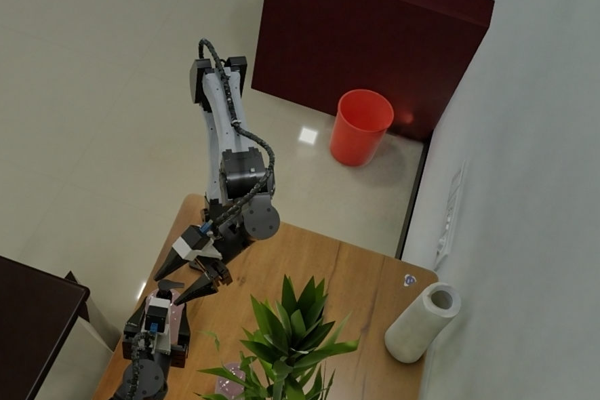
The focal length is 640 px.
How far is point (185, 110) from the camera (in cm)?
252.5
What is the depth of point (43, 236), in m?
2.18
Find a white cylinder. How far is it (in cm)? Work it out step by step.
Location: (405, 342)
Edge pixels: (407, 307), (437, 335)
Apparent size = sqrt((437 - 407)^2 + (335 - 307)^2) = 41 px
Physical size ≈ 7.6 cm
Depth = focal length * physical size / apparent size = 640 * 7.6 / 41 = 118.6 cm
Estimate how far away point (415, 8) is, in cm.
207.7
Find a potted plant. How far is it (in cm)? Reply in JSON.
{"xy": [282, 344], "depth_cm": 70.6}
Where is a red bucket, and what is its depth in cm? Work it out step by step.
Location: (354, 110)
Edge pixels: (339, 163), (375, 92)
Apparent size = sqrt((375 - 339)^2 + (163 - 92)^2) = 80 px
Physical size ≈ 29.1 cm
Depth = focal length * physical size / apparent size = 640 * 29.1 / 80 = 232.8 cm
